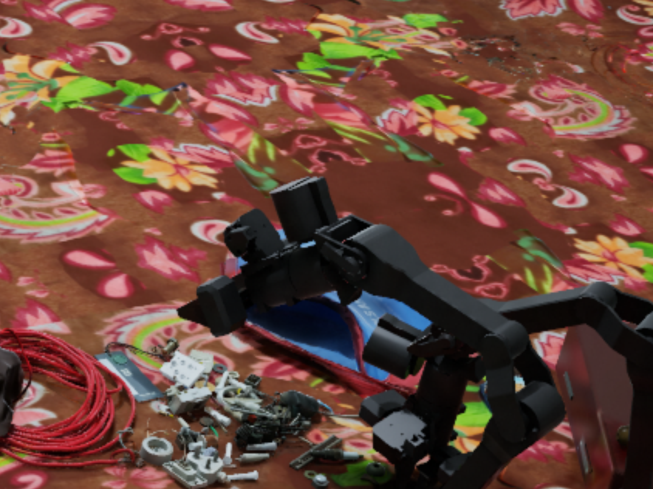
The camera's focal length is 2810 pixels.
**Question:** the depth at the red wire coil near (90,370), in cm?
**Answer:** The depth is 355 centimeters.

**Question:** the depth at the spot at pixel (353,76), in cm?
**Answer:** The depth is 454 centimeters.

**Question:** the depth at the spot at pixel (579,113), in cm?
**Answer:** The depth is 463 centimeters.

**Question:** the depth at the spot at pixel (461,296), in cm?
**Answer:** The depth is 310 centimeters.

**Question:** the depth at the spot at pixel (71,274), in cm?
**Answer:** The depth is 380 centimeters.

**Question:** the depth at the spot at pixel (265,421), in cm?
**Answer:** The depth is 356 centimeters.

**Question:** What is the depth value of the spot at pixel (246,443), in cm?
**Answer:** Depth: 354 centimeters.

